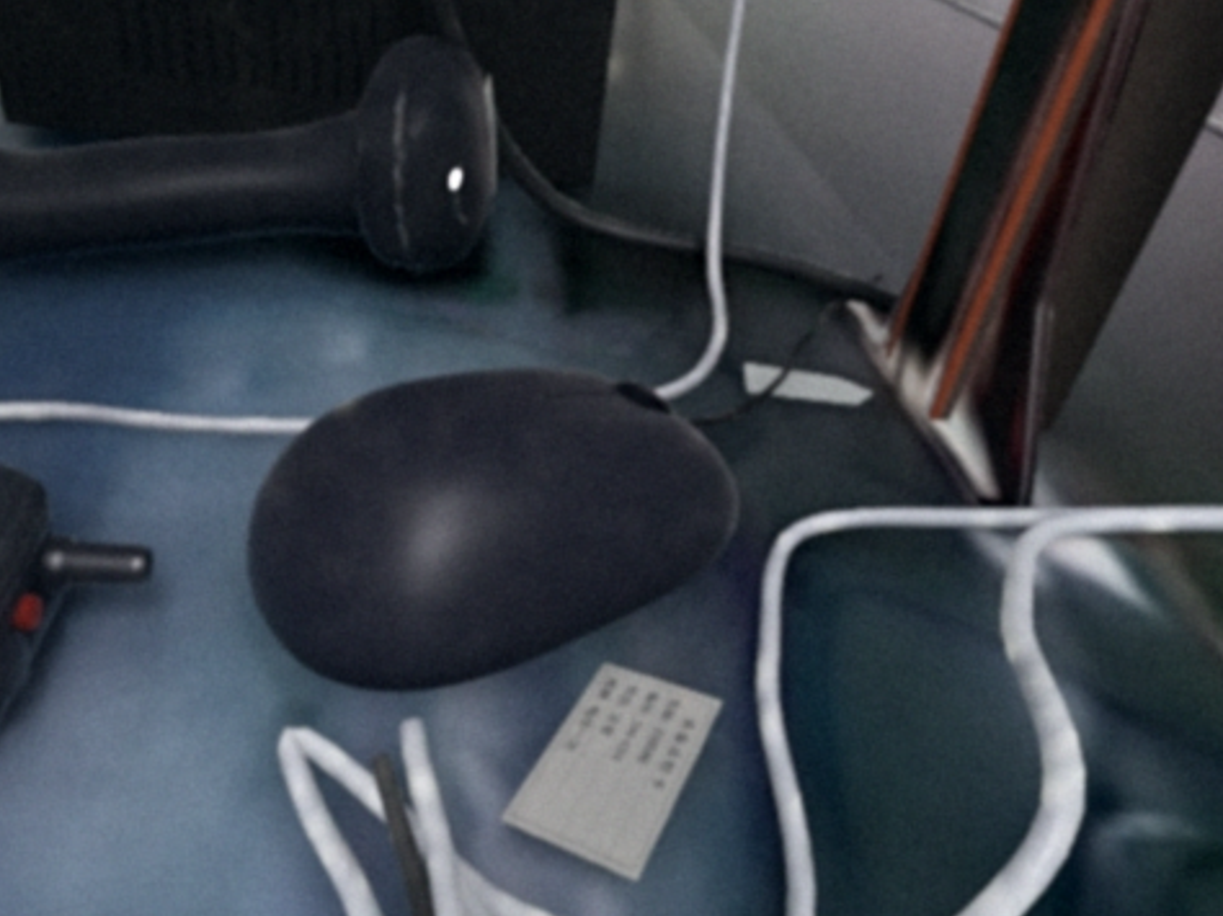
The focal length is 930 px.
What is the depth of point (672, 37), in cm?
74.7
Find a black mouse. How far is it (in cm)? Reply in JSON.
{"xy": [543, 537], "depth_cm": 17.9}
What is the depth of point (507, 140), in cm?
35.1
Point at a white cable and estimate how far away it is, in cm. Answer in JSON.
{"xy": [685, 385], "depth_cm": 28.4}
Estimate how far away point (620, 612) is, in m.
0.201
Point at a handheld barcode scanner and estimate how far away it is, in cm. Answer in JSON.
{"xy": [42, 202], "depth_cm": 27.2}
